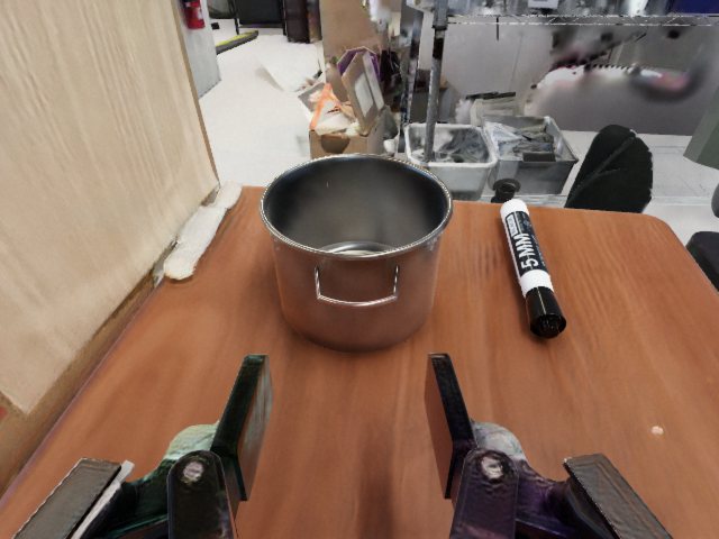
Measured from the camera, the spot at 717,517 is 16 cm away.
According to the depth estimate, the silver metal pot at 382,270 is 19 cm from the camera.
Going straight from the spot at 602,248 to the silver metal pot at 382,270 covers 19 cm.
